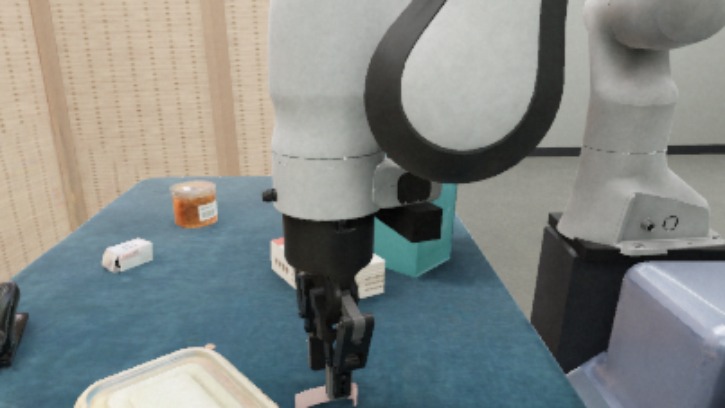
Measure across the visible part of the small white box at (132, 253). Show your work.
Real span ≈ 7.8 cm
Edge pixels: (102, 263), (152, 247)
Span in the image = √((152 − 102)² + (263 − 247)²) = 52 px
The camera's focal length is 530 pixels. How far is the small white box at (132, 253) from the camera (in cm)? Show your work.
Depth = focal length × real span / span in the image = 530 × 7.8 / 52 = 79.5 cm
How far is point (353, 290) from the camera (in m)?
0.419
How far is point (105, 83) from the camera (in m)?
1.534
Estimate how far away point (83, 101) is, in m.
1.542
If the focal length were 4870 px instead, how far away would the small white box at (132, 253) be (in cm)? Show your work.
Depth = focal length × real span / span in the image = 4870 × 7.8 / 52 = 730.5 cm
